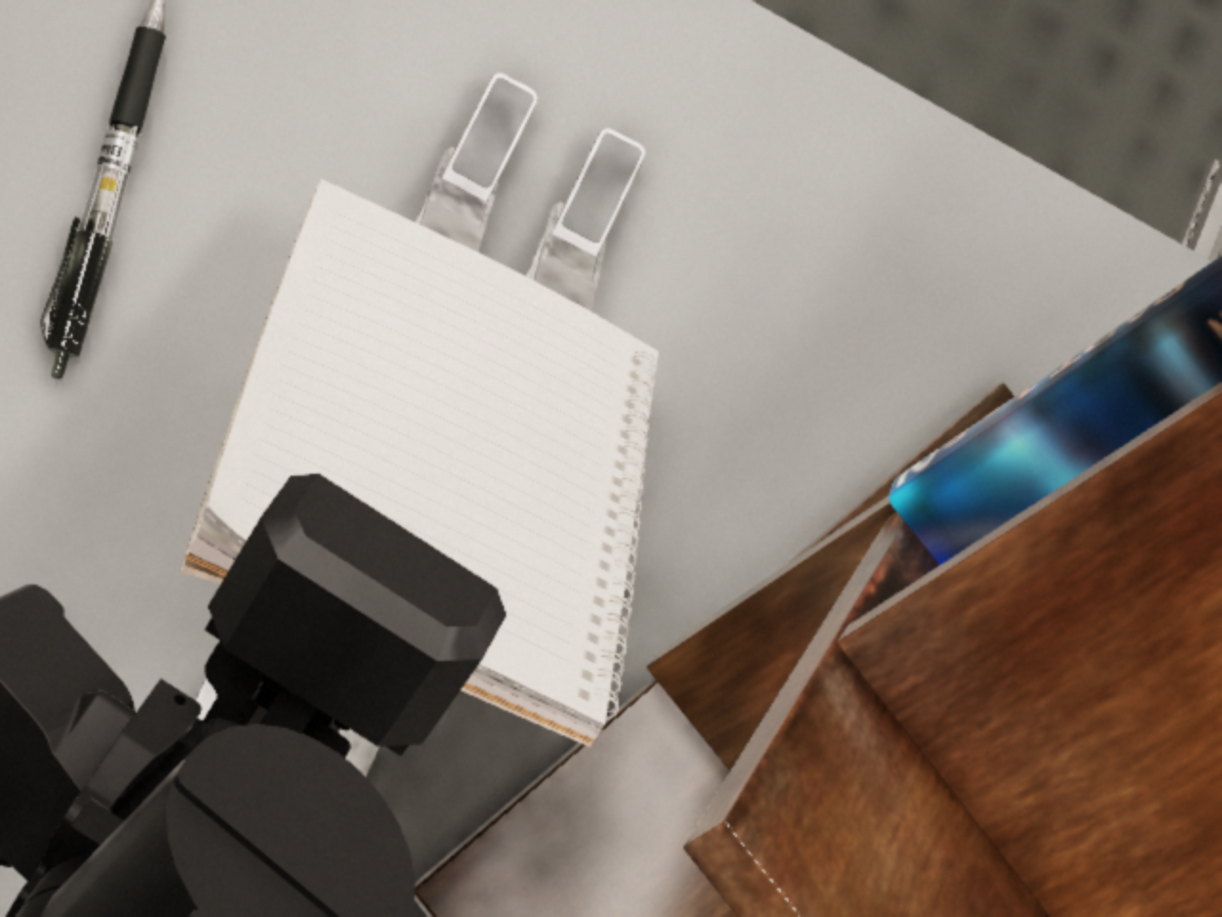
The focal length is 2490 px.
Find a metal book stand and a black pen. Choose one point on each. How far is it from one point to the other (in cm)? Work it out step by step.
Metal book stand: pixel (610, 172), depth ≈ 90.8 cm
Black pen: pixel (130, 94), depth ≈ 87.9 cm
Difference in the image plane ≈ 17.3 cm
Depth difference = 90.8 - 87.9 = 2.9 cm
Straight-line distance = √(difference in the image plane² + depth difference²) = √(17.3² + 2.9²) = 17.5 cm
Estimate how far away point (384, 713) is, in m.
0.587
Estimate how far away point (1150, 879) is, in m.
0.681
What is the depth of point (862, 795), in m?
0.656
